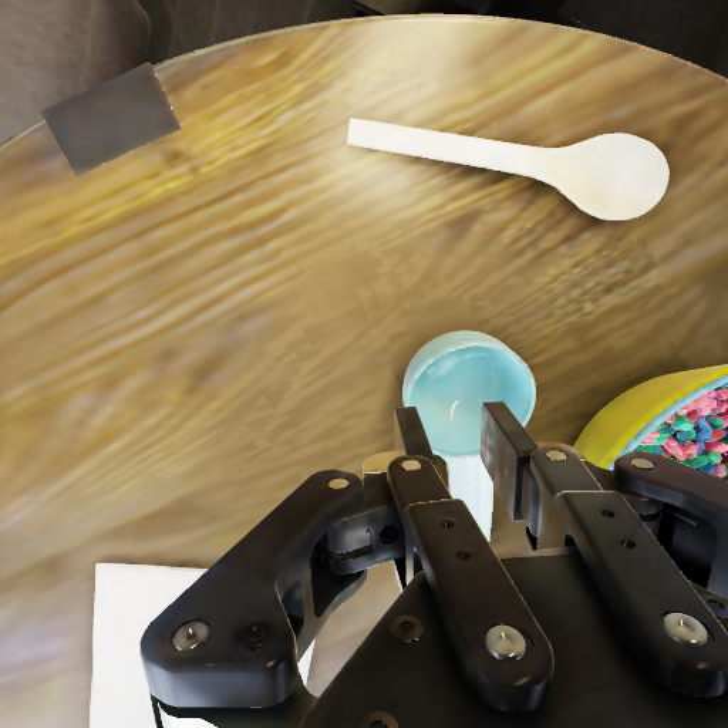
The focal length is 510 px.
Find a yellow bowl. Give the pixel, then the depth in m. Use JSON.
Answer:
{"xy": [609, 421], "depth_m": 0.241}

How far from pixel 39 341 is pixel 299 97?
165mm

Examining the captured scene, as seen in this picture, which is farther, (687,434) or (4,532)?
(4,532)

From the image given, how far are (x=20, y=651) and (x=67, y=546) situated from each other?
0.077m

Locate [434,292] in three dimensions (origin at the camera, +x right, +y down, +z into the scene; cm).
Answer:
(3.4, -3.5, 25.0)

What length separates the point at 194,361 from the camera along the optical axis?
0.250m

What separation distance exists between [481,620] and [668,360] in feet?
0.819

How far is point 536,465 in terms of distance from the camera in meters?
0.123

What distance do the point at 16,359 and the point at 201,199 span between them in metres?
0.117

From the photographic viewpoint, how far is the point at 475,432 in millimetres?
256

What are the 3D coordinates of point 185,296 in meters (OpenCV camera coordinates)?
(-0.084, -0.032, 0.241)

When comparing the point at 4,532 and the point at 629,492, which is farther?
the point at 4,532

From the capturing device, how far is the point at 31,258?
23.0 cm

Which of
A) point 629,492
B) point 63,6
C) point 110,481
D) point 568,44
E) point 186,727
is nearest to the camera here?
point 186,727

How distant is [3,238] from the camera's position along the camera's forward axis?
0.744ft

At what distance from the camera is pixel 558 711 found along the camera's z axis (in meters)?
0.066

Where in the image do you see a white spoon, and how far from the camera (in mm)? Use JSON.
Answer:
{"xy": [603, 172], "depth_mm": 239}

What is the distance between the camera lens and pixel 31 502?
10.40 inches

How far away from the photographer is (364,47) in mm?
217
